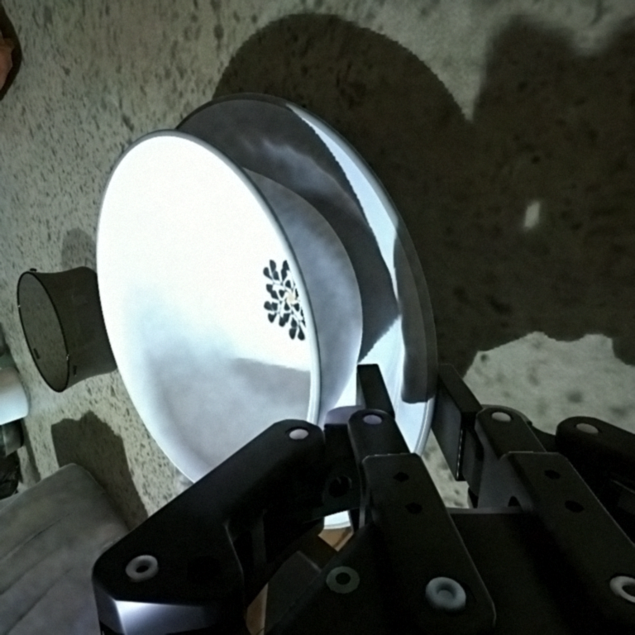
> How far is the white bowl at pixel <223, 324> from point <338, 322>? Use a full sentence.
As the crow flies, the white bowl at pixel <223, 324> to point <338, 322> is 0.112 metres.
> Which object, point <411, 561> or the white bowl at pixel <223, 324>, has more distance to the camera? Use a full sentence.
Out of point <411, 561> and the white bowl at pixel <223, 324>, the one further from the camera is the white bowl at pixel <223, 324>.
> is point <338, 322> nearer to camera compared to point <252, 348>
yes
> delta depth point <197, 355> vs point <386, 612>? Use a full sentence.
The distance from the camera to point <197, 355> exceeds that to point <386, 612> by 0.185 metres.
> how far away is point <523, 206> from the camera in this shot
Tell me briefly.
The distance between the lens and point <523, 206> is 0.162 metres.
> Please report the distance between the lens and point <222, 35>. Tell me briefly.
The distance from the camera to point <222, 35> is 0.241 metres.
